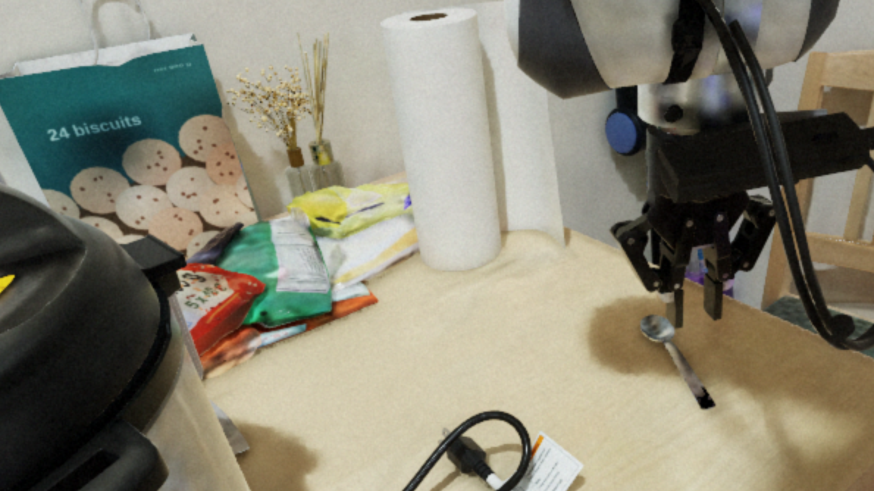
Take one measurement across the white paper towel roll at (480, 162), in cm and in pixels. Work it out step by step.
Physical size ≈ 28.9 cm
Edge pixels: (454, 6), (497, 256)
Size in the image = √((497 - 454)² + (256 - 6)²) = 254 px
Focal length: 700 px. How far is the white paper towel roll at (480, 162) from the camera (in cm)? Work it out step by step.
Depth = focal length · physical size / size in the image = 700 · 28.9 / 254 = 79.6 cm
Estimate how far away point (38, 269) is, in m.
0.32
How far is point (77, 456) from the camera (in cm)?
27.8
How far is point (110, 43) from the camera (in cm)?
87.5
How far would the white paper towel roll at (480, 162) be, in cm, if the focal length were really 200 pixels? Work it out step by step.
Depth = focal length · physical size / size in the image = 200 · 28.9 / 254 = 22.8 cm
